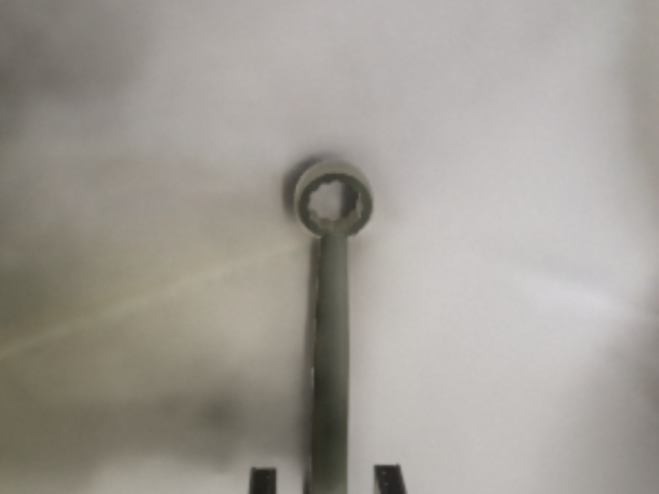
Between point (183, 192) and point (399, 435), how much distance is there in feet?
0.317

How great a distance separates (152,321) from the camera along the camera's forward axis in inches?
7.63

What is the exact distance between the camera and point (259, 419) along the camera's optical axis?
0.203 m

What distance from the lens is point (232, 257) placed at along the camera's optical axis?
190 millimetres

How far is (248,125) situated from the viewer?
181mm

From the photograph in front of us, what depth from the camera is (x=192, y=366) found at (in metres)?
0.198

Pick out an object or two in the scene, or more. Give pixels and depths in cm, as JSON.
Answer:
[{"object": "grey combination wrench", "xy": [335, 383], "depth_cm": 19.4}]

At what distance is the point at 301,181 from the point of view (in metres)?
0.179

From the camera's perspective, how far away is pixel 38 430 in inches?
7.89

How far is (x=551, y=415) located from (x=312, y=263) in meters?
0.085

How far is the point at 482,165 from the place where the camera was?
18.7cm

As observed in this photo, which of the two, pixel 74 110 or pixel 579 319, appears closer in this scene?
pixel 74 110

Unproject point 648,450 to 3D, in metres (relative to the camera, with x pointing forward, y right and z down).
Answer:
(0.211, 0.096, 0.061)

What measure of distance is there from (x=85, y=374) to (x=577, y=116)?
158mm

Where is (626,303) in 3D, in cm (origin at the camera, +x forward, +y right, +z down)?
(19.9, 8.5, 1.6)

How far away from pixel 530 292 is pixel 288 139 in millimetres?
82
